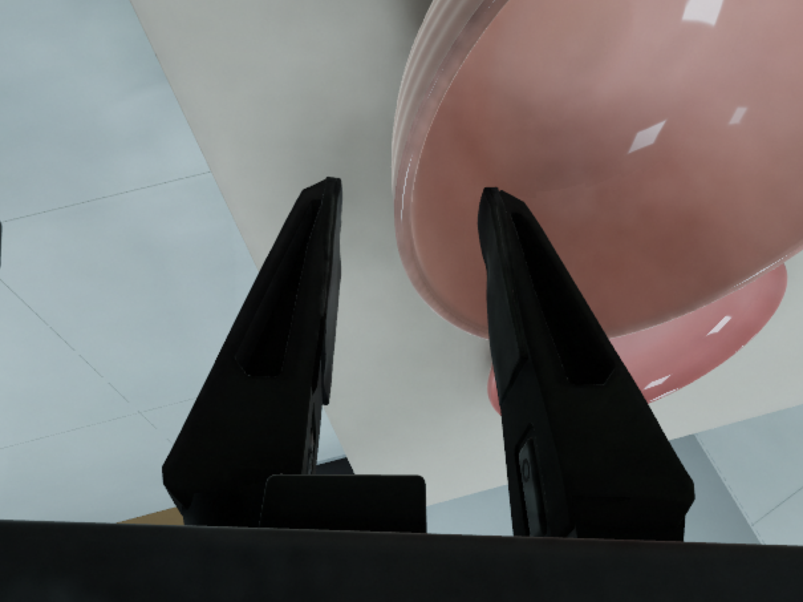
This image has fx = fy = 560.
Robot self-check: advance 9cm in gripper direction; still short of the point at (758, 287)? yes
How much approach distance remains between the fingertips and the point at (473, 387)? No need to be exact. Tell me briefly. Close to 9cm.
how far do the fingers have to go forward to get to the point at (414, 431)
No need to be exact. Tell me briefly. Approximately 9cm.
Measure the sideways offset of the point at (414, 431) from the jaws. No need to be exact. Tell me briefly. About 1cm to the right, I think.
